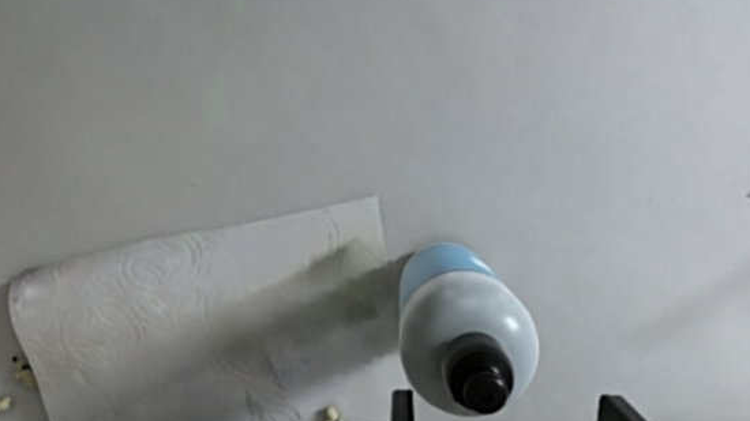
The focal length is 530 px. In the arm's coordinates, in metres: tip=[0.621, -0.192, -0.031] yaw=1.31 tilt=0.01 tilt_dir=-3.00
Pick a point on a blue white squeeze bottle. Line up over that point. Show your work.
Blue white squeeze bottle: pixel (432, 290)
Where the gripper would land: (489, 387)
Error right in the image ≈ -0.018 m
Error up in the image ≈ 0.023 m
Image right, in the arm's axes = (cos(yaw), sin(yaw)) = (cos(1.31), sin(1.31)) = (0.258, 0.966)
Image up, in the arm's axes = (-sin(yaw), cos(yaw)) = (-0.966, 0.258)
Move = error right × image right + error up × image up = -0.018 × (0.258, 0.966) + 0.023 × (-0.966, 0.258) = (-0.027, -0.011) m
New position = tip + move = (0.621, -0.192) + (-0.027, -0.011) = (0.594, -0.203) m
Length of the move = √((-0.027)² + (-0.011)²) = 0.029 m
Lined up before moving (within 0.02 m)? 0.029 ≥ 0.02, so no
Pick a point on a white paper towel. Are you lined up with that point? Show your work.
White paper towel: pixel (109, 380)
Where the gripper would land: (489, 387)
Error right in the image ≈ -0.251 m
Error up in the image ≈ -0.086 m
Image right, in the arm's axes = (cos(yaw), sin(yaw)) = (cos(1.31), sin(1.31)) = (0.258, 0.966)
Image up, in the arm's axes = (-sin(yaw), cos(yaw)) = (-0.966, 0.258)
Move = error right × image right + error up × image up = -0.251 × (0.258, 0.966) + (-0.086) × (-0.966, 0.258) = (0.018, -0.265) m
New position = tip + move = (0.621, -0.192) + (0.018, -0.265) = (0.639, -0.457) m
Length of the move = √(0.018² + (-0.265)²) = 0.266 m
Lined up (within 0.02 m)? 0.266 ≥ 0.02, so no
